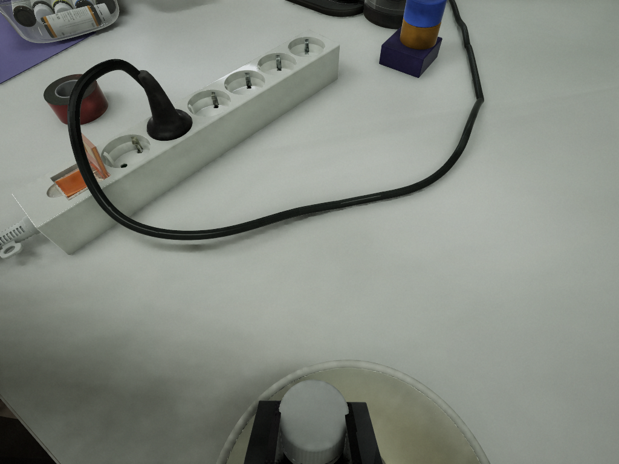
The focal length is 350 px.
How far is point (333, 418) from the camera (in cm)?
10.2
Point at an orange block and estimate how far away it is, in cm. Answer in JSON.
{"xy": [425, 36], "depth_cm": 37.8}
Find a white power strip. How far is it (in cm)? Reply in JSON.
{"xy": [263, 83], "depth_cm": 35.0}
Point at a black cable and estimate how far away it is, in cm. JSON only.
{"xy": [301, 211], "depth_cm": 28.5}
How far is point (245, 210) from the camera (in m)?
0.302
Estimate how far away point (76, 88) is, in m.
0.231
